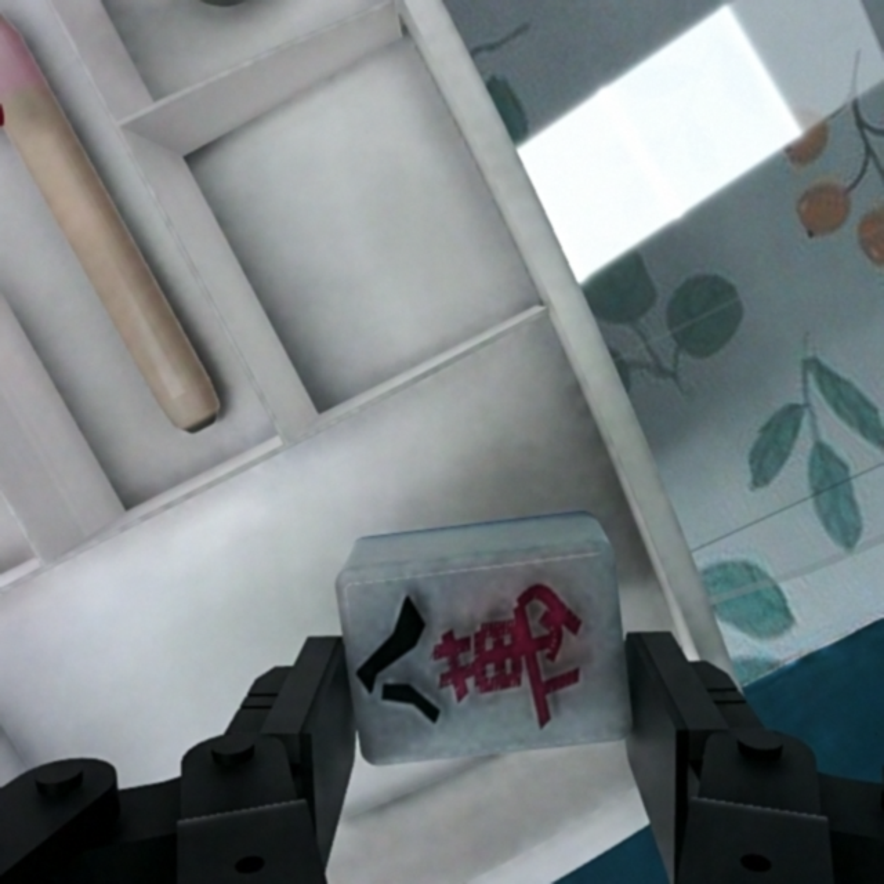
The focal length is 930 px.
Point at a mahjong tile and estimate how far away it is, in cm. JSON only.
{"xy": [481, 642], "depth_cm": 14.3}
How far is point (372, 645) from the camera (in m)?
0.144
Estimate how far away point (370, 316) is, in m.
0.188
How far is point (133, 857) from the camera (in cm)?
10.1
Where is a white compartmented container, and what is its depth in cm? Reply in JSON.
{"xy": [84, 508], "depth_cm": 18.0}
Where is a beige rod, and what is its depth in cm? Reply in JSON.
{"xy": [120, 267], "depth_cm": 17.7}
